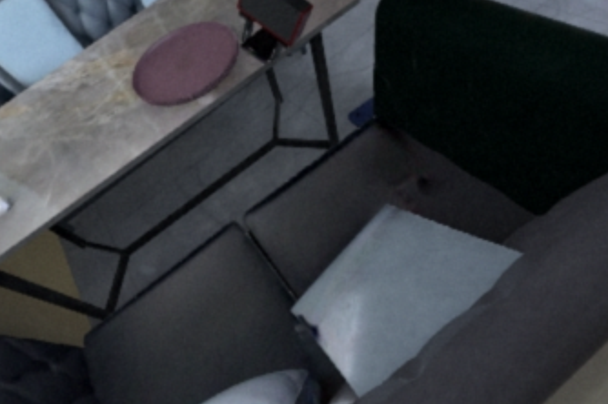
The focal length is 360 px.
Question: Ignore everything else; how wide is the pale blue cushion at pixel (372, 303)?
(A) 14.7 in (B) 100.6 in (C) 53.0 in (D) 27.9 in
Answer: A

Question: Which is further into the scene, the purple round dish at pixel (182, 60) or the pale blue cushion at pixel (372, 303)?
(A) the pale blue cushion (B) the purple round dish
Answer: B

